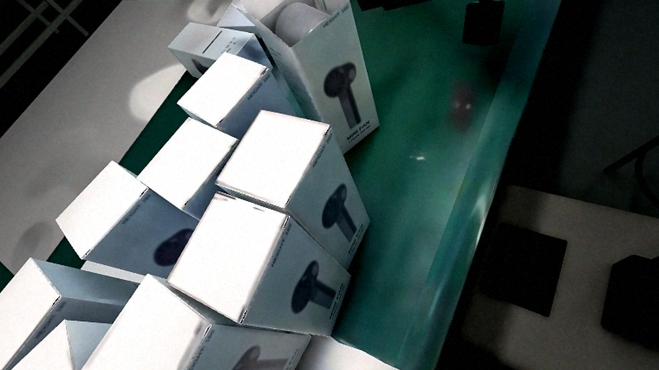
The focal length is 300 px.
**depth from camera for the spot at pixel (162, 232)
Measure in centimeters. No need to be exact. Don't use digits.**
twenty-eight centimetres

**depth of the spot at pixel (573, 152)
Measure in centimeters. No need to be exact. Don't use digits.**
one hundred seven centimetres

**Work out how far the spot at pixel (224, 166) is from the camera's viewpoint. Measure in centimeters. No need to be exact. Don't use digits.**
twenty-four centimetres

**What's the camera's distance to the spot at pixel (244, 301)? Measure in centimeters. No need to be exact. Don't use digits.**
eighteen centimetres

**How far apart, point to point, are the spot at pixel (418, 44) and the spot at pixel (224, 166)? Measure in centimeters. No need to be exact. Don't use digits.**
thirty-nine centimetres

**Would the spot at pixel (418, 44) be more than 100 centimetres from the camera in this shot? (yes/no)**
no

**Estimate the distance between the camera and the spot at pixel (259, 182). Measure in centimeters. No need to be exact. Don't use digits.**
twenty-one centimetres

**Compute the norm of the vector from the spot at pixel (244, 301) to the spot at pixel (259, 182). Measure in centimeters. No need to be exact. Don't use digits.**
eight centimetres

